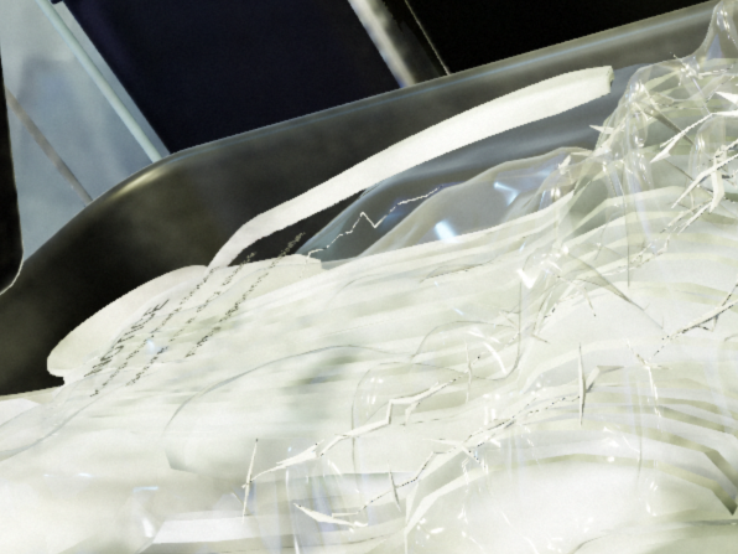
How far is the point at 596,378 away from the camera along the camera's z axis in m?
0.19

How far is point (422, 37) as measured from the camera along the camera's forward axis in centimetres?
38.0

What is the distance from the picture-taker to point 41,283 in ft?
1.22

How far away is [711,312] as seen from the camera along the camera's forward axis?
18.8cm

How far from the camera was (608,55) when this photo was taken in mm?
293

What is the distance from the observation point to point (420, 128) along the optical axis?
1.080ft

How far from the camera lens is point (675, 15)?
11.17 inches

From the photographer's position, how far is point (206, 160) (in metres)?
0.37

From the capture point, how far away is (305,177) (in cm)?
35.7
